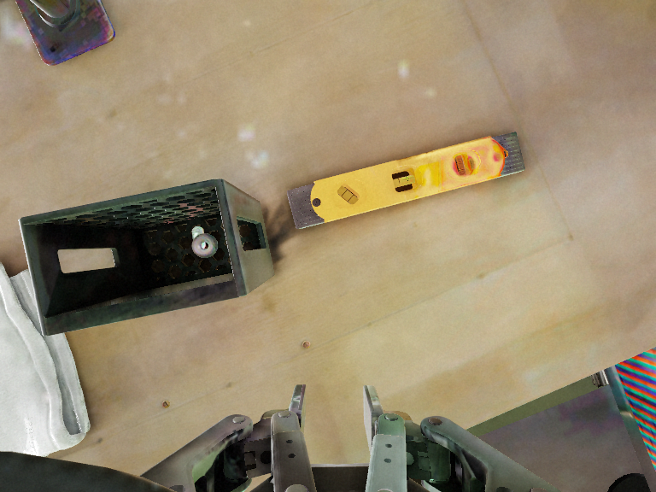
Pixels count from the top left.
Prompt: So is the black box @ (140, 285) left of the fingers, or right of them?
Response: I'd say left.

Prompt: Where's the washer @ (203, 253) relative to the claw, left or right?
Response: Left, judging by the image.

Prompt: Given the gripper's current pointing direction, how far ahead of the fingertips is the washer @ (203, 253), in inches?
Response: Close to 5.7 inches.

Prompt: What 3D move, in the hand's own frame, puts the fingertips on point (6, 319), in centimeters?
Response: In the end effector's own frame, reaching point (6, 319) takes a move of 32.2 centimeters to the left, 2.1 centimeters up and 14.4 centimeters forward.

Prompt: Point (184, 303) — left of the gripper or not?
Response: Yes

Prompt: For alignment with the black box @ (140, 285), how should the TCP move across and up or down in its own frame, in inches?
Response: Go 7.4 inches to the left and 2.2 inches up.

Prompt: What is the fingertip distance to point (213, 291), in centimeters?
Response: 10.2 centimeters from the fingertips.

